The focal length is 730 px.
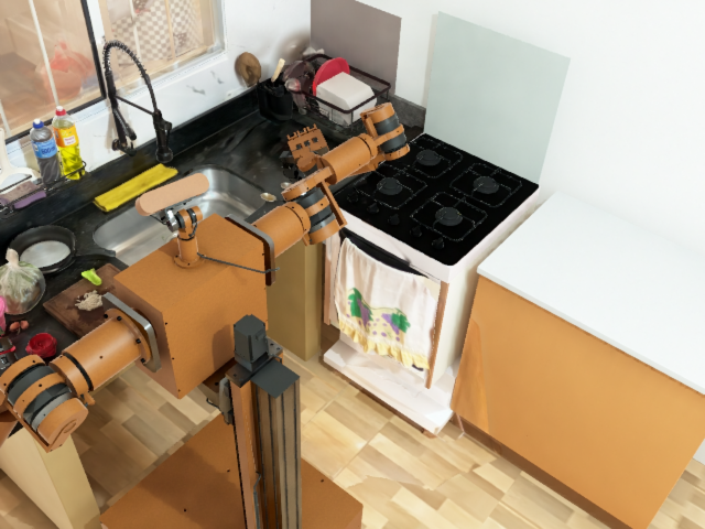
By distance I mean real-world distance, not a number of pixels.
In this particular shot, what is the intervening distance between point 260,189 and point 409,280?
0.64 m

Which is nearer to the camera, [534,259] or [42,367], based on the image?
[42,367]

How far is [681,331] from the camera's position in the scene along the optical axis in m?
2.17

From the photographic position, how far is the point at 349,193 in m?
2.56

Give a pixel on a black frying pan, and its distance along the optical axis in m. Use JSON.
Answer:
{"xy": [36, 248], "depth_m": 2.319}

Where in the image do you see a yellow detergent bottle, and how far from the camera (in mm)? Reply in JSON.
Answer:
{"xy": [62, 131], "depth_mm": 2167}

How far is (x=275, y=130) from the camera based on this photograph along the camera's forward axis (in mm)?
2885

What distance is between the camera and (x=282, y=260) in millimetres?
2886

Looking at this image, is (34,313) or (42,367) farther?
(34,313)

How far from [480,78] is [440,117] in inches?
10.14

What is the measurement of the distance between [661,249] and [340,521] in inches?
54.45

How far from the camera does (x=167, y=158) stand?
2.35m

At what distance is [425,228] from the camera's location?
2437mm

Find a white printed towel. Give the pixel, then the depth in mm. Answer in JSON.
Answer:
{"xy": [361, 292], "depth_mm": 2603}

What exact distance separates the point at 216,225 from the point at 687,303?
1.48 m

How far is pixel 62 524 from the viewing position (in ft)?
8.18

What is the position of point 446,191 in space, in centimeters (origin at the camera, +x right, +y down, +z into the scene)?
(33.6, -26.1, 259.7)

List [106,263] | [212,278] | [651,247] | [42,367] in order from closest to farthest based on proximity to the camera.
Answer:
1. [42,367]
2. [212,278]
3. [106,263]
4. [651,247]

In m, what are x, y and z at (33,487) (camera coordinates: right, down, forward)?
(-1.088, 0.761, 2.487)

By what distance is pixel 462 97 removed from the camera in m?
2.66
